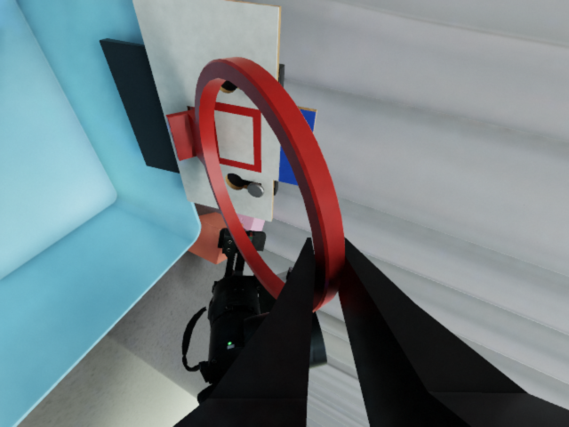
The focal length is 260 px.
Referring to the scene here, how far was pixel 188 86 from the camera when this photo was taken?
0.14 m

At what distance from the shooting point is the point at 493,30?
0.885 feet

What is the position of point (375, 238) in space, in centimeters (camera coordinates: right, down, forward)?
(16.8, 4.7, 47.7)

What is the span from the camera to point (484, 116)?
1.005 feet

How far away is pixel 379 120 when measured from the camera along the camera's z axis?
0.37 m

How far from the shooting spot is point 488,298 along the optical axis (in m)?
0.43

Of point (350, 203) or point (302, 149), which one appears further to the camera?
point (350, 203)

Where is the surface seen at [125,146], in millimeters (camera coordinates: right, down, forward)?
(-131, -55, 213)

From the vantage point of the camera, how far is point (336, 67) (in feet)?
1.13

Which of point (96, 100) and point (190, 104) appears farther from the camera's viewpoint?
point (96, 100)

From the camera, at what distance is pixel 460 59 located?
11.21 inches

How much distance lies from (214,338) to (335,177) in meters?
0.30

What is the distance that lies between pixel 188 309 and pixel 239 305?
277 millimetres

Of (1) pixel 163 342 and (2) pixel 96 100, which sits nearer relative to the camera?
(2) pixel 96 100

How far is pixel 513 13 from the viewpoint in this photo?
0.848ft

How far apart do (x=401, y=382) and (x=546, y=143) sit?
1.338 ft

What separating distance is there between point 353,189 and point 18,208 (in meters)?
0.40
